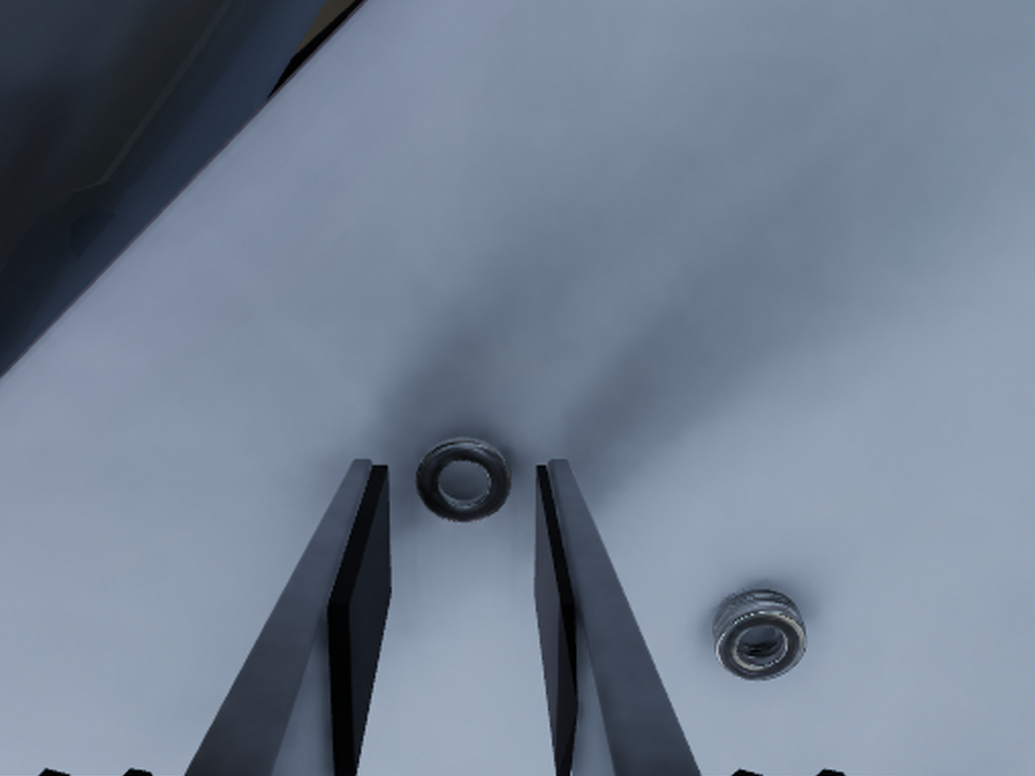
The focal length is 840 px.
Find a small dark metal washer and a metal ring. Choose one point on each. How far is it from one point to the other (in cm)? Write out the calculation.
Small dark metal washer: at (443, 510), depth ≈ 17.5 cm
Metal ring: at (727, 661), depth ≈ 18.4 cm
Offset in the image plane ≈ 7.1 cm
Depth offset = 18.4 − 17.5 = 0.9 cm
Straight-line distance = √(offset in the image plane² + depth offset²) = √(7.1² + 0.9²) = 7.2 cm
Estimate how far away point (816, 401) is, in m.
0.169
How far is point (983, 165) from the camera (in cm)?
15.1
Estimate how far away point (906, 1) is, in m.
0.141
